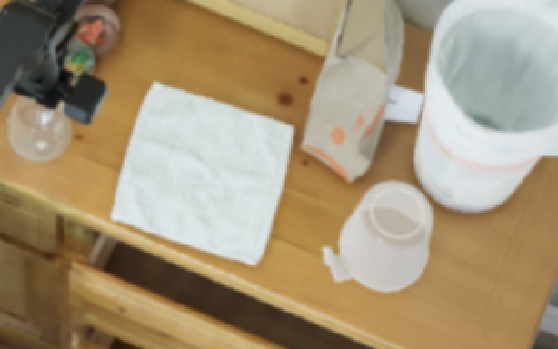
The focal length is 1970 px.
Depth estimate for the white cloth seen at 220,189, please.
Approx. 2.83 meters

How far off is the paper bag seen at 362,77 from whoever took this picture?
Approx. 2.66 meters

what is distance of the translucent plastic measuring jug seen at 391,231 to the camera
Approx. 2.70 meters

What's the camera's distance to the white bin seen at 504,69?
Approx. 2.79 meters

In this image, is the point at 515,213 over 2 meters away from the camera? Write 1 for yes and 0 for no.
1

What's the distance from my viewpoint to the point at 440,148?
Approx. 2.71 meters

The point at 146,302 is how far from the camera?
Approx. 2.87 meters

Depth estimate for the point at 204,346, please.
Approx. 2.92 meters

